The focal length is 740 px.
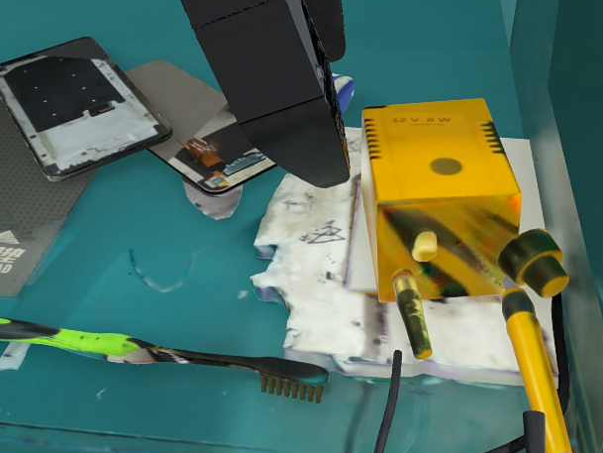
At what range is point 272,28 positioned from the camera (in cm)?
19.8

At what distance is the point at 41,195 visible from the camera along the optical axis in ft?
1.317

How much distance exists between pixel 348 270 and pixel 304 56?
0.150m

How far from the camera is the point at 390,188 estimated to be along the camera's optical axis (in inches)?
11.92

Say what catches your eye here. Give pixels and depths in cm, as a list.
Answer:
- yellow soldering station [434,244]: 29.6 cm
- black cables [386,428]: 26.3 cm
- yellow soldering iron [530,349]: 28.0 cm
- green-and-black toothbrush [267,369]: 28.6 cm

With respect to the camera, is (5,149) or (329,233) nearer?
(329,233)

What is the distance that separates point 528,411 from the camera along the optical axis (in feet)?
0.774

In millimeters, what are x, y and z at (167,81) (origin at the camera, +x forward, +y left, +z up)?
(491, 88, 96)

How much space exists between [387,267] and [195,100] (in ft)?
0.702

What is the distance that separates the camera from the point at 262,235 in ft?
1.172

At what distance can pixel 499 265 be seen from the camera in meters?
0.309

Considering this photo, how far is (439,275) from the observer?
1.025 ft

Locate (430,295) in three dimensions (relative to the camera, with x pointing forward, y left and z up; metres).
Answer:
(0.317, -0.055, -0.030)

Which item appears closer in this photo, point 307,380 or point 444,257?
point 307,380

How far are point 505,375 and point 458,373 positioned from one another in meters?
0.018

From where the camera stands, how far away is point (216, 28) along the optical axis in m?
0.199

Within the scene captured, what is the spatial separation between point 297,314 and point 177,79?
0.778 feet
